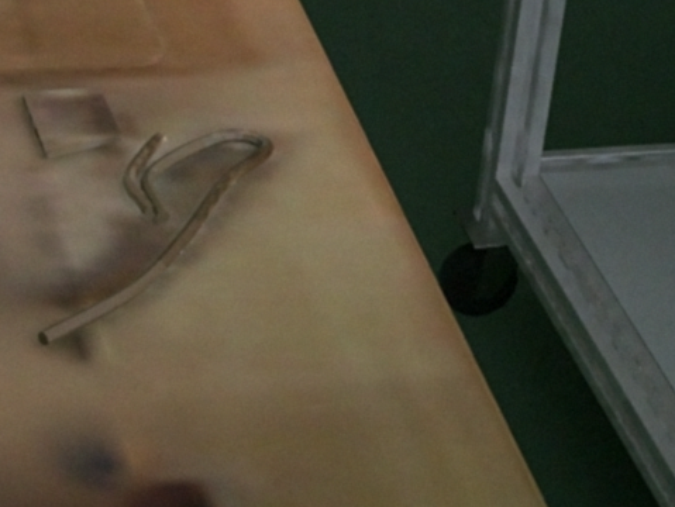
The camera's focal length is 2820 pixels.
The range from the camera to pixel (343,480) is one hundred two centimetres.
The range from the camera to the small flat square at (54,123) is one hundred twenty-one centimetres.
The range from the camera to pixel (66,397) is one hundred five centimetres.
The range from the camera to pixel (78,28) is one hundred twenty-eight centimetres.
